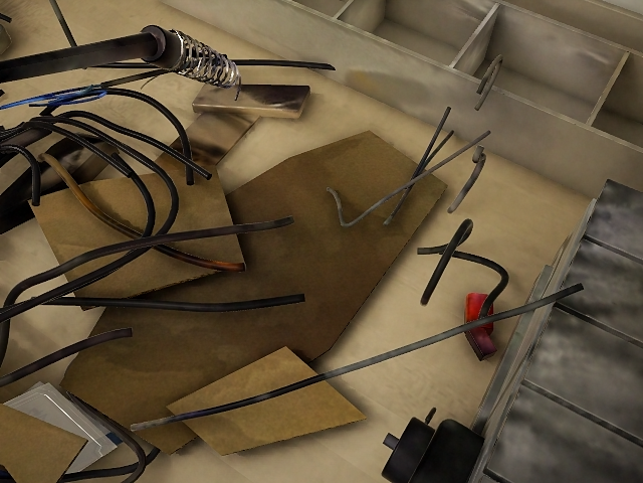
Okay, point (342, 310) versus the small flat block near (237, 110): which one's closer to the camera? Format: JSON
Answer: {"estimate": "point (342, 310)"}
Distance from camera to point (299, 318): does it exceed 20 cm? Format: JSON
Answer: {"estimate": true}
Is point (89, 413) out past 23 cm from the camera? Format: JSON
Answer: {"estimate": true}
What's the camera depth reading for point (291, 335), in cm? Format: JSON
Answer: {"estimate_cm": 43.7}
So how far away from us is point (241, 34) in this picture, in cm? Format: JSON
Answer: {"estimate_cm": 61.1}
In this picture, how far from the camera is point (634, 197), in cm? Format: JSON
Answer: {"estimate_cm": 37.0}
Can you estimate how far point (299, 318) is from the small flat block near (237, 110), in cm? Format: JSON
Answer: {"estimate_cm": 22.2}
